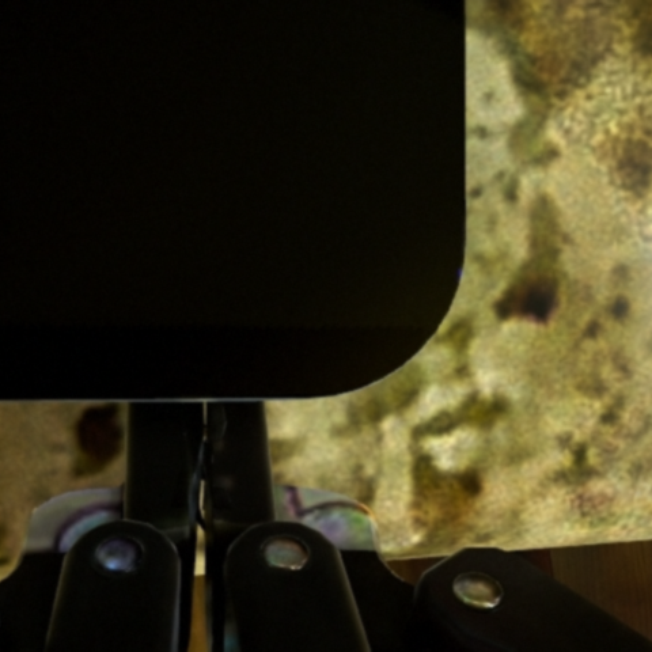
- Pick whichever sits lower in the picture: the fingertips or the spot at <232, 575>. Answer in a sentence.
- In the picture, the spot at <232, 575> appears lower than the fingertips.
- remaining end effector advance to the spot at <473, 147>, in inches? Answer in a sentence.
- The along-axis distance from the fingertips to the spot at <473, 147> works out to 1.3 inches.
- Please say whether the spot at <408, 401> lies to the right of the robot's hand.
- Yes.
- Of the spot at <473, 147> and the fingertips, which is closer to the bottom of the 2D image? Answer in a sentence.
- The fingertips are closer to the bottom edge than the spot at <473, 147>.
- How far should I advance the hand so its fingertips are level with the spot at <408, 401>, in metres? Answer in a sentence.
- The remaining forward travel before the fingers are even with the spot at <408, 401> is 0.016 metres.
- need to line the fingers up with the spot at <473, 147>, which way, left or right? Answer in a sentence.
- Aligning the TCP with the spot at <473, 147> requires a shift to the right.
